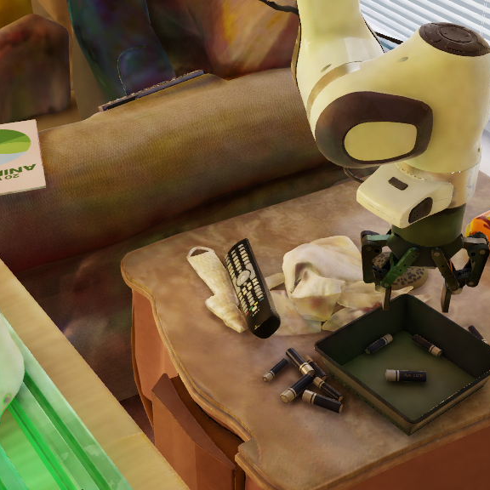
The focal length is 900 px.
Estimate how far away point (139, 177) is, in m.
1.385
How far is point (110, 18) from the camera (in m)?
1.508
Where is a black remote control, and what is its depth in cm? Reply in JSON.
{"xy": [263, 308], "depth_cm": 118.8}
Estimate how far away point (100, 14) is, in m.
1.513
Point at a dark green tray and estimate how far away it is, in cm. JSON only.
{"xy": [449, 369], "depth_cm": 115.5}
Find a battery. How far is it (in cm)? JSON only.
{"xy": [410, 377], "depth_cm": 113.3}
